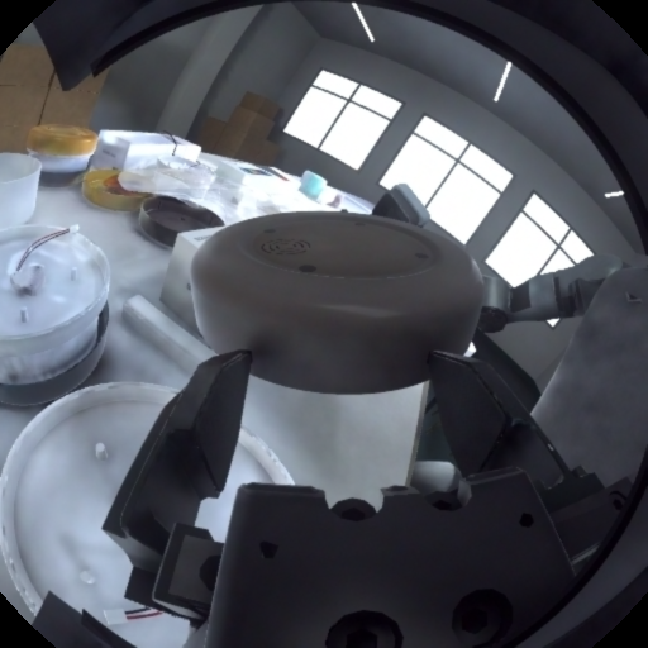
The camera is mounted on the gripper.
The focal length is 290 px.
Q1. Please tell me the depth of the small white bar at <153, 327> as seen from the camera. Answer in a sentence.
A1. The distance between the lens and the small white bar at <153, 327> is 266 mm.

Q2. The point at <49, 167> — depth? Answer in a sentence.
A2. Seen from the camera, the point at <49, 167> lies at a depth of 323 mm.

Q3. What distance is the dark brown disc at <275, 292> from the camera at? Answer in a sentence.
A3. The distance from the camera to the dark brown disc at <275, 292> is 101 mm.

